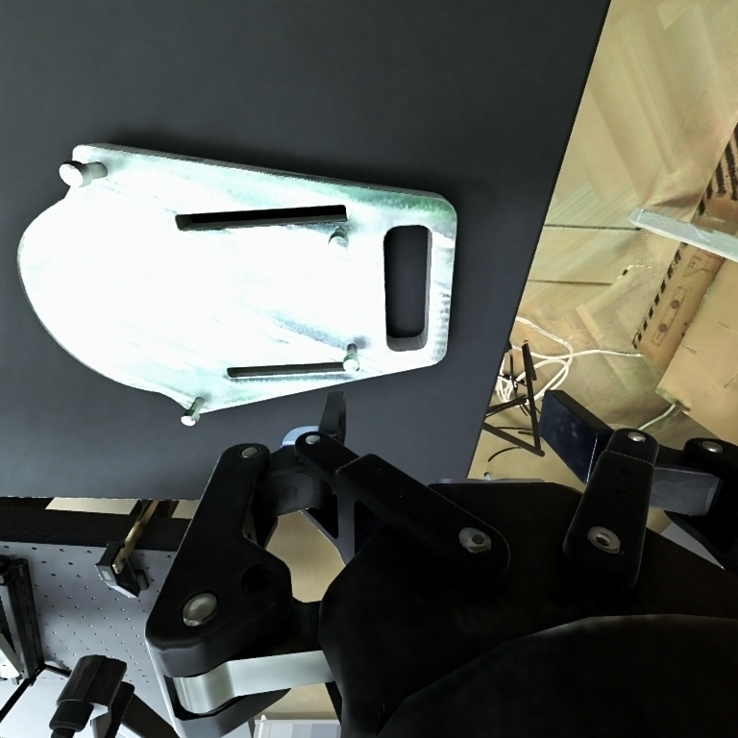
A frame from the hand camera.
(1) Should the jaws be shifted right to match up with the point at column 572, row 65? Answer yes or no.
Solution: yes
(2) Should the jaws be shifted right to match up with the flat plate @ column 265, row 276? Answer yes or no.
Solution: no
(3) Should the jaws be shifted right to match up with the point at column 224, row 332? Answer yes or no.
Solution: no
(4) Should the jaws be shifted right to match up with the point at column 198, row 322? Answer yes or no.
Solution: no
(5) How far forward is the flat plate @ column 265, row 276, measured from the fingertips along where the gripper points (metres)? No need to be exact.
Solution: 0.08 m along the approach axis.
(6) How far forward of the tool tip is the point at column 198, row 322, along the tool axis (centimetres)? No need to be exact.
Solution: Approximately 9 cm.
